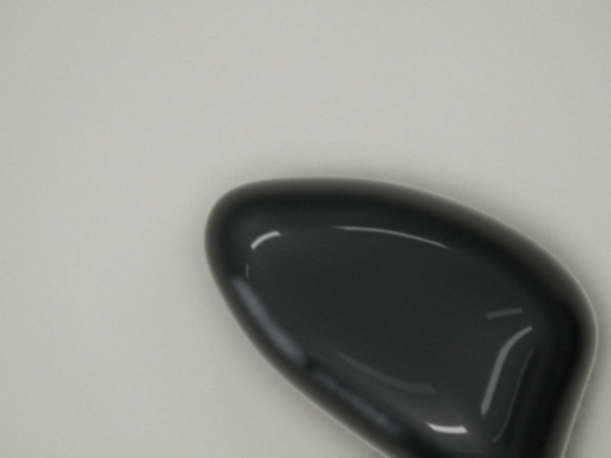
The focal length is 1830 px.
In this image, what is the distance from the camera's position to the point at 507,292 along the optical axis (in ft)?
1.30

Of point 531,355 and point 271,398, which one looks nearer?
point 531,355

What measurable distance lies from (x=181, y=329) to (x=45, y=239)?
0.04 meters

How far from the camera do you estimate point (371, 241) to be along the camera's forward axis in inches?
15.84

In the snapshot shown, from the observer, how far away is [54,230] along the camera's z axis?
1.483 ft

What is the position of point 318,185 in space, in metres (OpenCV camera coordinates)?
(0.003, -0.010, 0.418)

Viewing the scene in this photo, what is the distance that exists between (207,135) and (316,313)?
0.246 ft

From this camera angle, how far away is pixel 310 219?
0.41 metres

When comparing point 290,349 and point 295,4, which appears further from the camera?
point 295,4

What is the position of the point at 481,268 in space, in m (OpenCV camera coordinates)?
(0.038, 0.009, 0.398)

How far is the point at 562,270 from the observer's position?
1.340ft

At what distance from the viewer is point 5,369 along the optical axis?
1.449 ft

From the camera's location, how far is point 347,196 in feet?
1.35

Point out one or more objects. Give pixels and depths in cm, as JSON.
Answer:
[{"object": "black computer mouse", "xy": [414, 313], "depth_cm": 39.4}]

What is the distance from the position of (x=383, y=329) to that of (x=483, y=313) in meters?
0.02

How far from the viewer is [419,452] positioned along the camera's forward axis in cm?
39.0

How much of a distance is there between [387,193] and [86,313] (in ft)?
0.27

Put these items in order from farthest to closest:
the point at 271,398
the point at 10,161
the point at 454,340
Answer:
the point at 10,161 → the point at 271,398 → the point at 454,340
